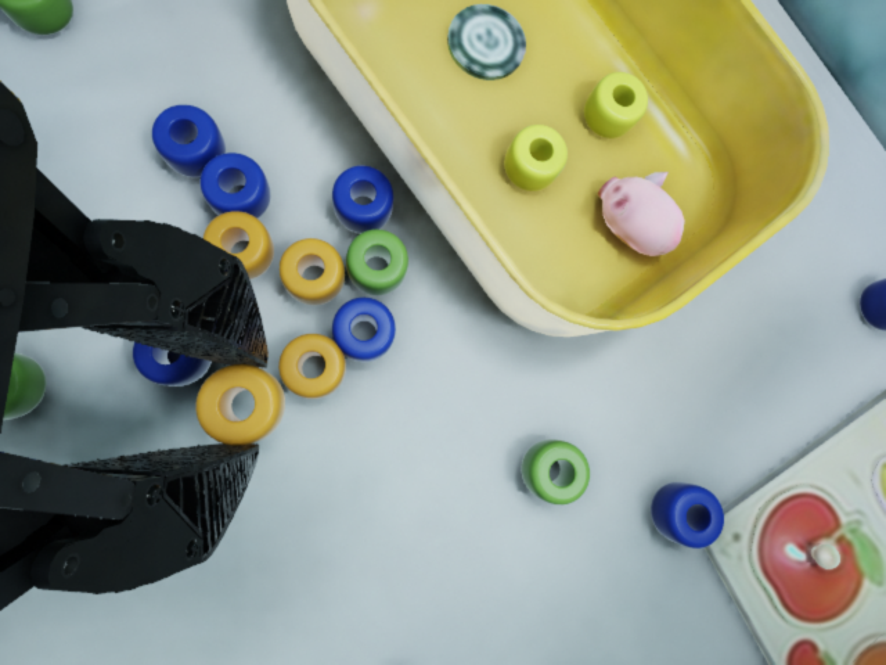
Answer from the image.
Find the gripper displacement, left-right and up-down in the camera view, that aligns it with the blue bead near (683,506). Answer in centimeters. Tell me briefly.
Answer:
Go 17.1 centimeters right and 4.4 centimeters down.
What offset, measured in the gripper's frame, separates the fingertips from the fruit peg puzzle board near (841,449)? Answer in centimeters. Tell me briefly.
Answer:
Shift 26.0 centimeters right, 2.0 centimeters down and 10.5 centimeters forward.
From the tips of the fingers, how far forward along the approach axis is the pink pig toy near (643,223)? Answer in centimeters. Tell me briefly.
Answer:
Approx. 5.9 centimeters.
Suppose you drive the end effector forward by 20 centimeters. Would you still come up short of the blue bead near (683,506)? Reply YES or NO.
Answer:
NO
Relative to my gripper, is the pink pig toy near (643,223) on the left or the right? Tell me briefly.
Answer:
Right!
In the end effector frame, what up/down move lines me up with the pink pig toy near (643,223)? Answer in centimeters. Tell me briefly.
Answer:
Jog 8.5 centimeters up.
